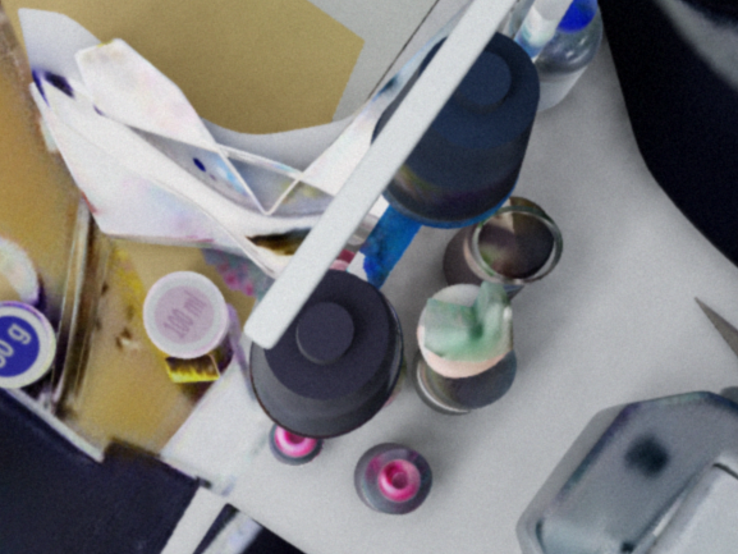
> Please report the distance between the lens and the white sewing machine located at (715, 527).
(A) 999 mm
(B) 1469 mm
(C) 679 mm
A
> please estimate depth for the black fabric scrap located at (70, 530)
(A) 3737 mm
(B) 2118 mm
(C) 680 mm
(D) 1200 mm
D
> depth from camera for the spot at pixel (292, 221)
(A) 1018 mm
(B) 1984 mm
A
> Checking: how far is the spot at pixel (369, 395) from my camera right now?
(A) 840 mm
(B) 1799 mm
A
